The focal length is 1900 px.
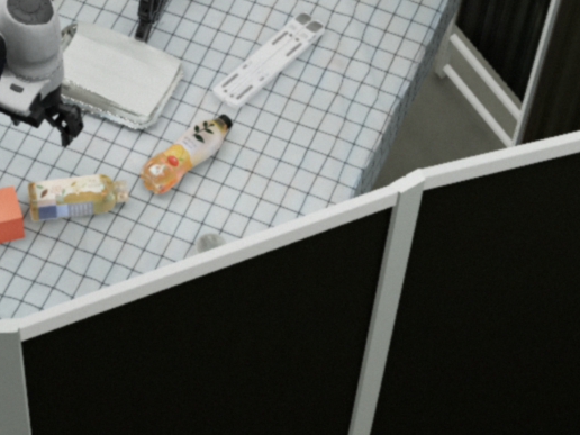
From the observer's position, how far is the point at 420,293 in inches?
102.60

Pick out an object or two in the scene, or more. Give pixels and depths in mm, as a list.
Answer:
- metallic tray (70,97): 3630 mm
- white folded laptop stand (295,36): 3727 mm
- orange cube box (2,226): 3401 mm
- yellow drink bottle (52,197): 3432 mm
- white sheet (150,74): 3658 mm
- orange drink bottle (181,152): 3505 mm

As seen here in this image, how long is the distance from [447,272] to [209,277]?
1.379 feet

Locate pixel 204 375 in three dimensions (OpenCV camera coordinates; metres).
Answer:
(-0.113, 0.208, 2.506)

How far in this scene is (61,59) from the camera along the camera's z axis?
3008 mm

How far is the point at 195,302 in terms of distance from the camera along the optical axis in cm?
233.5

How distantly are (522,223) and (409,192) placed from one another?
253 mm

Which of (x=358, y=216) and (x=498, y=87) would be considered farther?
(x=498, y=87)

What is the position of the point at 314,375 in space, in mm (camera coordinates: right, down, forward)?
(34, 221, 2659)

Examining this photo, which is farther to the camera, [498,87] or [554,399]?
[498,87]

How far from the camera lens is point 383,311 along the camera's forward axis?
2582 millimetres

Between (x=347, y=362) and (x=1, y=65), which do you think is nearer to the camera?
(x=347, y=362)

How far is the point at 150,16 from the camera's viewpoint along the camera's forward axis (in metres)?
3.62

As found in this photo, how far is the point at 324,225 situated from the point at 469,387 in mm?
695

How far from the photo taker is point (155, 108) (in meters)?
3.63

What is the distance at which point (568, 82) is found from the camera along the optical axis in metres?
3.10

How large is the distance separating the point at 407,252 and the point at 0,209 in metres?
1.14

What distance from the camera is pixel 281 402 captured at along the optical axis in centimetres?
268.3
